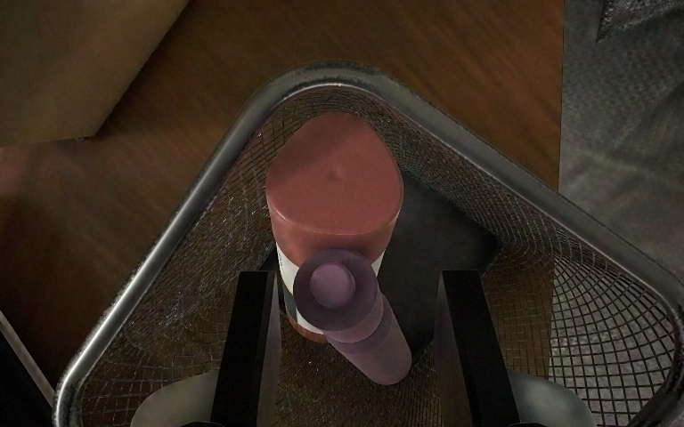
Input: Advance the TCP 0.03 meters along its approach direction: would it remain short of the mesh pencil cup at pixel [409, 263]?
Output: Yes
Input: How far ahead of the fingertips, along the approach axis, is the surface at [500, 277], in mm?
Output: 83 millimeters
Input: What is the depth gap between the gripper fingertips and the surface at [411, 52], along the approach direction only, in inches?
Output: 4.5 inches
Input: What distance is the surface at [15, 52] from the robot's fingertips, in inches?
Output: 3.6 inches
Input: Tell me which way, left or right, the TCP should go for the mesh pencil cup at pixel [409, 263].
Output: Right
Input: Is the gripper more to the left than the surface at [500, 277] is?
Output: Yes
